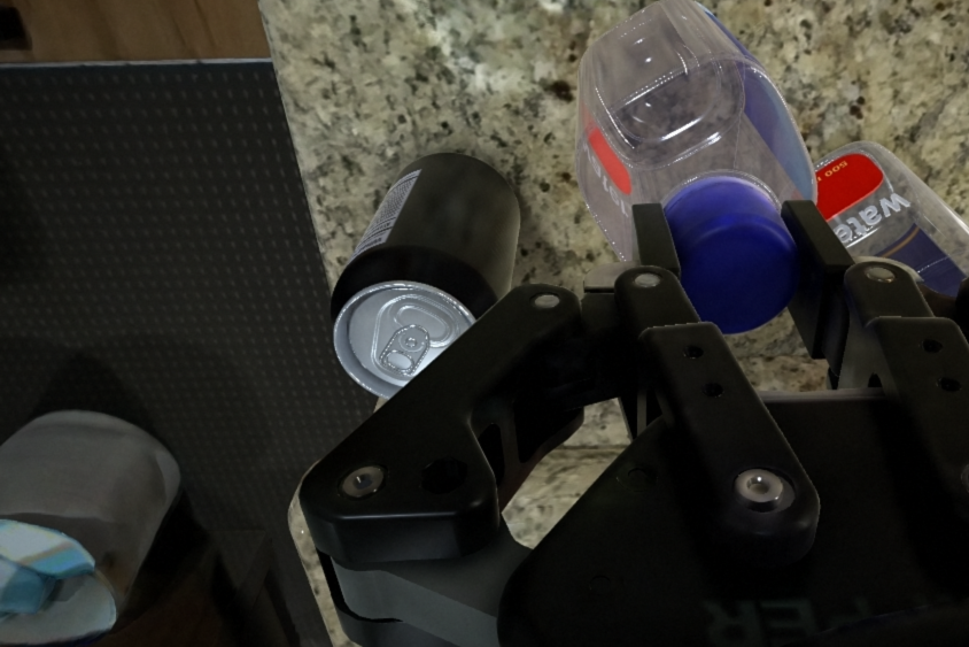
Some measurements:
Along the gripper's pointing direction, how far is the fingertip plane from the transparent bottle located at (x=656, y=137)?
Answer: 18 millimetres
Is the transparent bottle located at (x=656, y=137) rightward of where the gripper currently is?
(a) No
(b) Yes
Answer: a
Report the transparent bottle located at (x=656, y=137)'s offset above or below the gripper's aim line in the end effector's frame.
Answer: up: 20 millimetres
